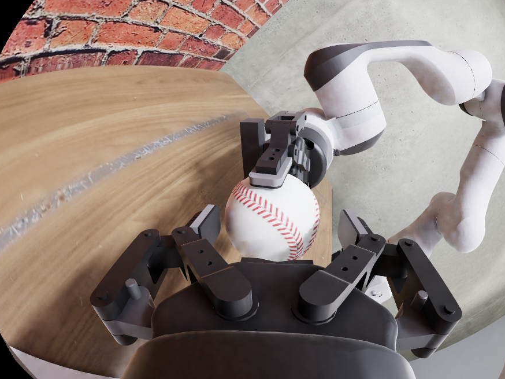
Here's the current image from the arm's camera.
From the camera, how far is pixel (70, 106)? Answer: 8.0 inches.
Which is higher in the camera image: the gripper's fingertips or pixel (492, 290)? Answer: The gripper's fingertips.
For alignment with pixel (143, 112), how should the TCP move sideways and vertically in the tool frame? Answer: Left: 10.5 inches and up: 4.1 inches.
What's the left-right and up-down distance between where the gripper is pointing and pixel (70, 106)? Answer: Left: 13.0 inches and up: 5.1 inches.
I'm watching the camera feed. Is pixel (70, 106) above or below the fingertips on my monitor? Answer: Above.
